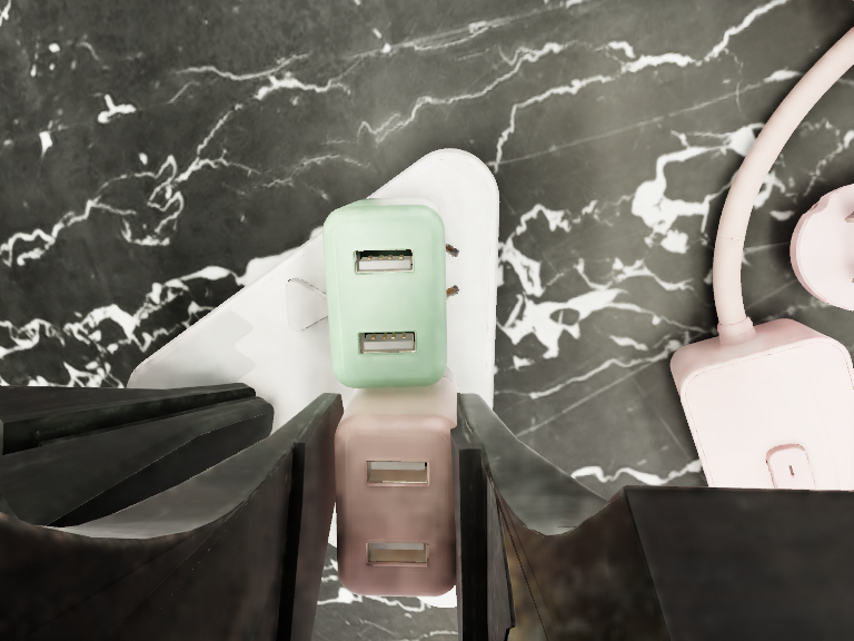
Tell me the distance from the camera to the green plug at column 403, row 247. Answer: 12.2 centimeters
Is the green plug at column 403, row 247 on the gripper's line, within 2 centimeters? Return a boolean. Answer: false
